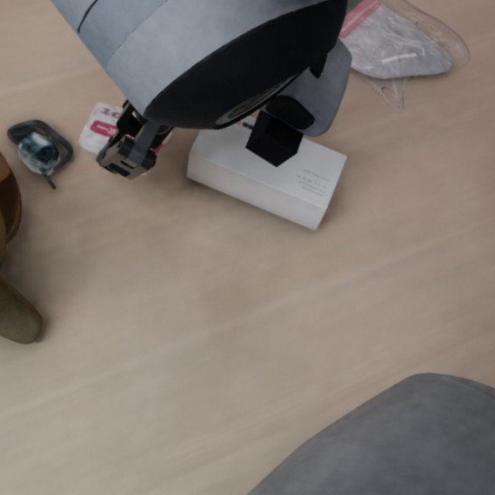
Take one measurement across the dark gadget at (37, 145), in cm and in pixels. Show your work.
Actual size ~ 5.7 cm
Edges: (13, 125), (61, 166)
Size in pixels = sqrt((61 - 13)**2 + (166 - 125)**2) = 63 px
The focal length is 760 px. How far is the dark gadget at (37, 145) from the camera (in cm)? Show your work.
Depth = focal length * actual size / size in pixels = 760 * 5.7 / 63 = 68.8 cm
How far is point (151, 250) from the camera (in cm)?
66.1
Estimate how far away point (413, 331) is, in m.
0.672
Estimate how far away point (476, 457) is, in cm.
22.7
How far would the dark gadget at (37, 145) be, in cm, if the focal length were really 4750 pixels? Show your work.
Depth = focal length * actual size / size in pixels = 4750 * 5.7 / 63 = 429.8 cm
